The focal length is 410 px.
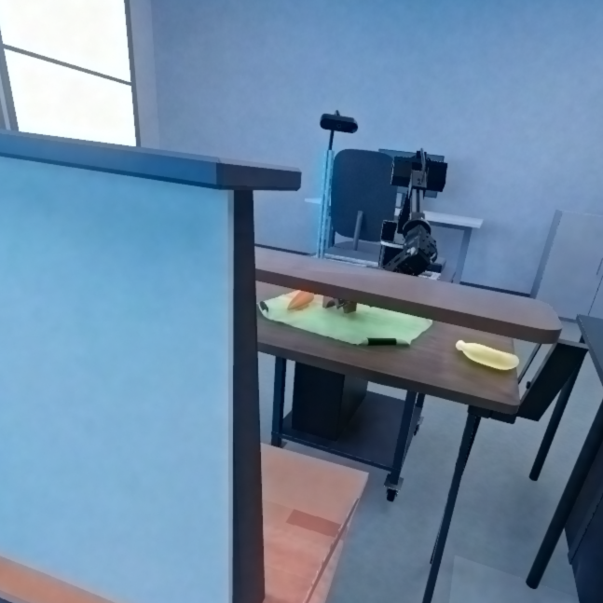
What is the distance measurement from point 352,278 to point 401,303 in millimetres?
90

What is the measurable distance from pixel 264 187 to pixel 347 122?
3.089 feet

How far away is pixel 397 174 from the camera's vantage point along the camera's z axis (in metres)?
0.83

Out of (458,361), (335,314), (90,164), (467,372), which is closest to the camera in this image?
(90,164)

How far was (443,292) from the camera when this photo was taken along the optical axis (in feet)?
1.57

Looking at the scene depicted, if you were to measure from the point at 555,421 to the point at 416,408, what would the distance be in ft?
1.63

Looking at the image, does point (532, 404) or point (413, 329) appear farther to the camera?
point (413, 329)

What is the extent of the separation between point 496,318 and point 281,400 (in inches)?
39.82

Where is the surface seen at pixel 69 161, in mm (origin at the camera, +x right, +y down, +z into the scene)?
(-99, -60, 209)

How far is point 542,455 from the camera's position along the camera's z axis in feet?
4.37

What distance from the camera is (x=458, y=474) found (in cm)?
70.3

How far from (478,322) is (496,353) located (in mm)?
216

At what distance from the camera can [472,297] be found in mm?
467

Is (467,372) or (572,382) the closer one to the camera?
(467,372)

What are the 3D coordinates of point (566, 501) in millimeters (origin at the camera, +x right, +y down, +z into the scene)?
(644, 479, 862)

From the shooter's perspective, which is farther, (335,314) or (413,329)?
(335,314)

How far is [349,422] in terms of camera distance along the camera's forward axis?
143.3 cm

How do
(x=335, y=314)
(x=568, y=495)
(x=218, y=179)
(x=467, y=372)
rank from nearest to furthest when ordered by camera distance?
(x=218, y=179)
(x=467, y=372)
(x=335, y=314)
(x=568, y=495)

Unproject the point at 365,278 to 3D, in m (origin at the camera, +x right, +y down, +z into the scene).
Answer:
(0.086, -0.027, 0.513)

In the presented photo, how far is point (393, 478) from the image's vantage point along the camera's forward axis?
120.6cm

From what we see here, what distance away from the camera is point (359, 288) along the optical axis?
1.516ft

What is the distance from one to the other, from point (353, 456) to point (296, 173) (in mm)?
1171

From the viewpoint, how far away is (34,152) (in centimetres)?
21.7
